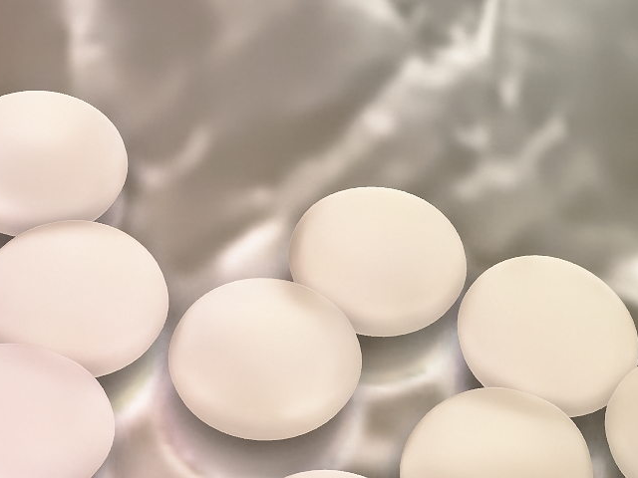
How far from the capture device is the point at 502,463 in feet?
1.749

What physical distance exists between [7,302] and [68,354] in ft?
0.058

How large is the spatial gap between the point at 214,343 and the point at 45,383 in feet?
0.115

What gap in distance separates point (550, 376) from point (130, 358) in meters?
0.082

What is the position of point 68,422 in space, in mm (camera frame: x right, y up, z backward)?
(-47, -34, -526)

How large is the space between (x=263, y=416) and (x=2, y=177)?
0.267 ft

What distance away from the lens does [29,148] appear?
1.910 feet

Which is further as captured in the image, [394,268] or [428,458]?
[394,268]

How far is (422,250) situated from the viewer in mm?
574

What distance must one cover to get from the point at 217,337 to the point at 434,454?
0.049m

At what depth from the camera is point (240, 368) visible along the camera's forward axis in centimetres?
54.3

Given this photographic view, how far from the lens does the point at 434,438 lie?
53.6cm

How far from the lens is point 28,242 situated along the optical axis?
56.2cm

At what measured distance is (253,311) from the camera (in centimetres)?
55.4

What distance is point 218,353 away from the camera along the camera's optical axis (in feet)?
1.789

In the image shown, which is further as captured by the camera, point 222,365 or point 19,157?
point 19,157

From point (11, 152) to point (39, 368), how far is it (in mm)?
63

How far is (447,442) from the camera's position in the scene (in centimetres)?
53.6

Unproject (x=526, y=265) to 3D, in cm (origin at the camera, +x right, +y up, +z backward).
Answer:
(4.2, -0.5, -57.5)

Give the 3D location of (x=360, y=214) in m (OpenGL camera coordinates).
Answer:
(0.008, 0.005, -0.579)
